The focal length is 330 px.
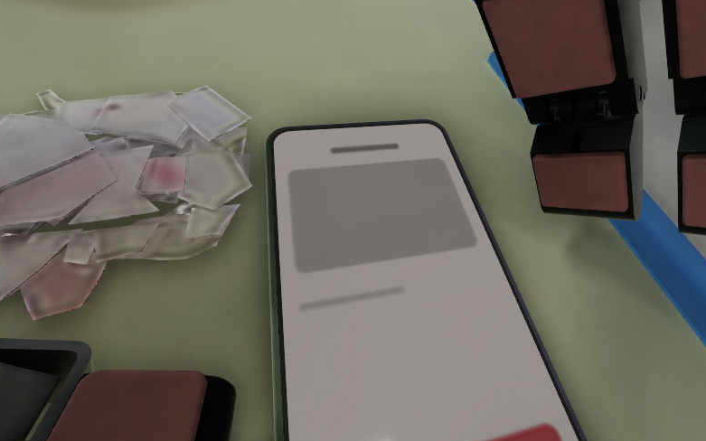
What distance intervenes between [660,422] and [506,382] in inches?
2.06

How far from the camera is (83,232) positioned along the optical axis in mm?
108

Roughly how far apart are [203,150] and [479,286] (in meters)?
0.108

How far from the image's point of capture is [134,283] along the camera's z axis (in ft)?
0.352

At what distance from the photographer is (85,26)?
0.170 m

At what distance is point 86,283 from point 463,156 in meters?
0.141

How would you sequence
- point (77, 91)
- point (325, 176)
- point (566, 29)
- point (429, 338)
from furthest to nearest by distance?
point (77, 91) > point (325, 176) > point (429, 338) > point (566, 29)

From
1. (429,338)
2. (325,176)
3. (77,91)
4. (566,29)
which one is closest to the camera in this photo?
(566,29)

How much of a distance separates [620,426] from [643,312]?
0.041 meters

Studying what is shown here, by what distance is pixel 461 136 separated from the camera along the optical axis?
0.149 meters

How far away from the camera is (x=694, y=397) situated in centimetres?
9.8

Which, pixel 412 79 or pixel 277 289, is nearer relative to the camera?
pixel 277 289

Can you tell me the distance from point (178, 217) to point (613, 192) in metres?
0.135

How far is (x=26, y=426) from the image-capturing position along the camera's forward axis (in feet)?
0.203

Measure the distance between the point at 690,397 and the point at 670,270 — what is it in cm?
4.4

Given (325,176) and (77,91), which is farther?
(77,91)

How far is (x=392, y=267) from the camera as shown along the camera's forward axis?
10.4cm

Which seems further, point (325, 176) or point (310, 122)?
point (310, 122)

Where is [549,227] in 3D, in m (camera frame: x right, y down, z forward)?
(0.080, 0.002, 0.127)

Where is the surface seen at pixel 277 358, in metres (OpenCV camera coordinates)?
(-0.019, 0.035, 0.090)

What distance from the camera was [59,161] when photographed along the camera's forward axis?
112 millimetres

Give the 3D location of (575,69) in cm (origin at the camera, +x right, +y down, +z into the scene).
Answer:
(5.4, -3.7, 7.2)

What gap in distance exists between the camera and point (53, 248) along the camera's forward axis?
0.106 m
